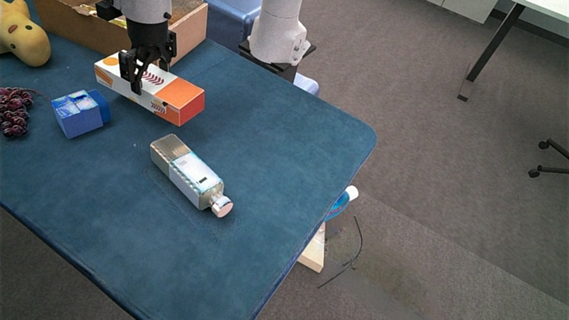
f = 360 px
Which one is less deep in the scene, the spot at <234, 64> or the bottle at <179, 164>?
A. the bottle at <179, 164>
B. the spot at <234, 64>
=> A
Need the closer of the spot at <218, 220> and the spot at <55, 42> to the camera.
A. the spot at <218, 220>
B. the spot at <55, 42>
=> A
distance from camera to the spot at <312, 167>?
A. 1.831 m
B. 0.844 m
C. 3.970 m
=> B
